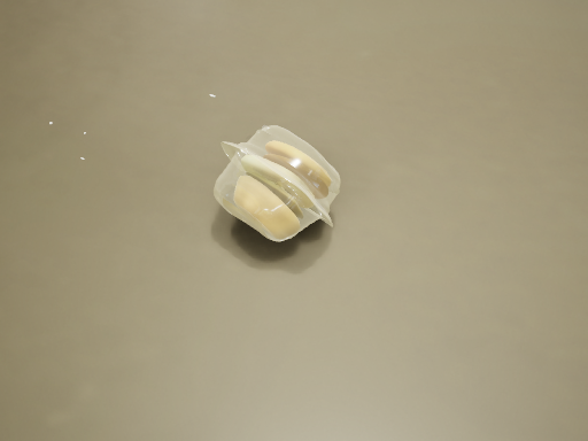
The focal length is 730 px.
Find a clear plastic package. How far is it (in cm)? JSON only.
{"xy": [294, 183], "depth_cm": 21.1}
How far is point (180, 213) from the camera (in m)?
0.245
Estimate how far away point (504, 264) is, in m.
0.231
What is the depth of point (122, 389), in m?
0.195
